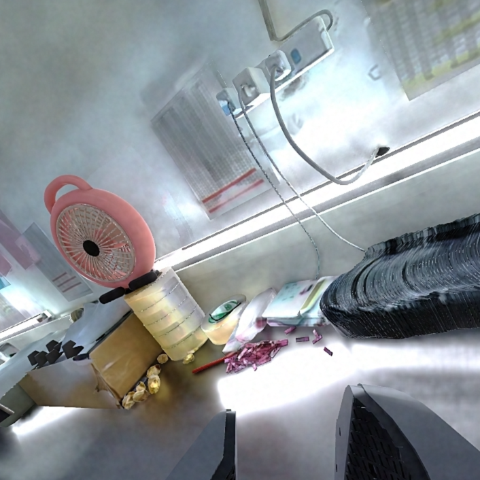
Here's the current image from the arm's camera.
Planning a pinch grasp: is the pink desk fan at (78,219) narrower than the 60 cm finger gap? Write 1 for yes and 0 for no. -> 1
